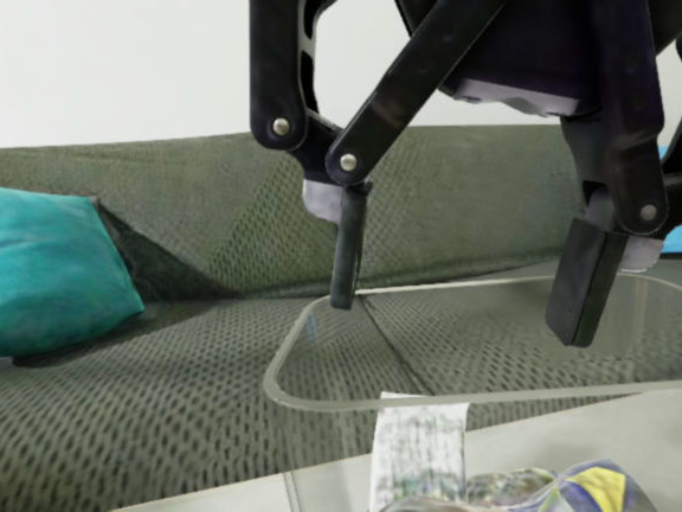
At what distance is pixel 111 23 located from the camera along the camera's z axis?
1012 mm

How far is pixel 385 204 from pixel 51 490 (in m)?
0.716

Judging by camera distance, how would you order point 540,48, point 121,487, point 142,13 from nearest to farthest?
point 540,48, point 121,487, point 142,13

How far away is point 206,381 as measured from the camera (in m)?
0.521

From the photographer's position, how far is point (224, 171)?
0.865 metres

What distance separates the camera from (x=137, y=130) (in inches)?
41.72

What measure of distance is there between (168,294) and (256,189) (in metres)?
0.272

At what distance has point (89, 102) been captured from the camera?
3.403ft

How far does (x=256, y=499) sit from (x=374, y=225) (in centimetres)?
69.0

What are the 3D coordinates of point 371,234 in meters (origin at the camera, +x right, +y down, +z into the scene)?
(0.071, -0.050, 0.916)

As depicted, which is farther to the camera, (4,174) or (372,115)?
(4,174)

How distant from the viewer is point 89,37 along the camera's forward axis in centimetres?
101.3

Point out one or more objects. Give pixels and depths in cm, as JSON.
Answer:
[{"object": "teal cushion", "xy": [25, 266], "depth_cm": 59.5}]

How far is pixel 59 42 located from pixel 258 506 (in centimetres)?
114.0

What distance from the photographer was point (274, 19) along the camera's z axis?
0.100 meters

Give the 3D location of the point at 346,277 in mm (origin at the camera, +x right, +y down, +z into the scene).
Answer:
(2, 6, 121)

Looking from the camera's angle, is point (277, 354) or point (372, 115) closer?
point (372, 115)

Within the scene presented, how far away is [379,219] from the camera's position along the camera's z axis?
0.918 m
